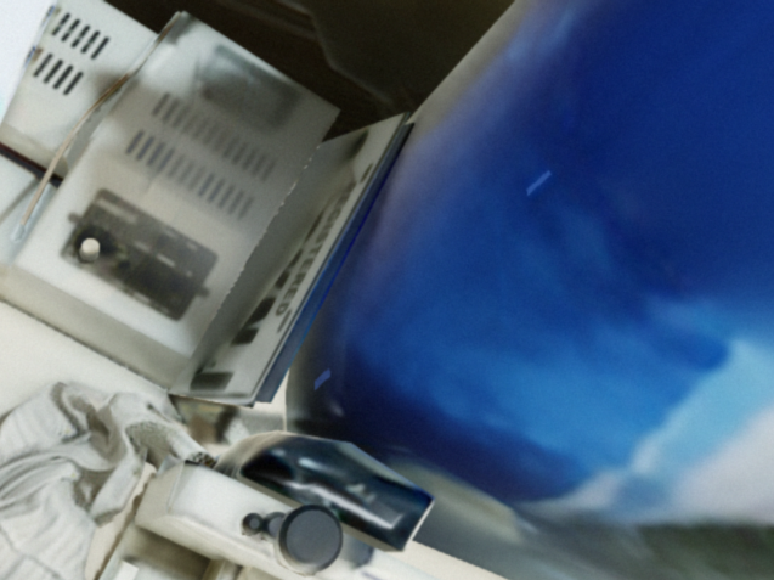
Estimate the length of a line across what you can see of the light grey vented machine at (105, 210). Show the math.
True span ≈ 22.1 cm
Edge pixels: (40, 318), (214, 30)
Span in pixels = √((214 - 40)² + (318 - 30)²) = 336 px
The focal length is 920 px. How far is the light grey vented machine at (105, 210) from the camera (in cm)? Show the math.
Depth = focal length × true span / span in pixels = 920 × 22.1 / 336 = 60.5 cm
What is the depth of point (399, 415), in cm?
58.7
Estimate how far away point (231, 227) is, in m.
0.586
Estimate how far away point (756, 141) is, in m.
0.352
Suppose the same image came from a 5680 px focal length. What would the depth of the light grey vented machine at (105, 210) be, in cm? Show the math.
Depth = focal length × true span / span in pixels = 5680 × 22.1 / 336 = 373.6 cm
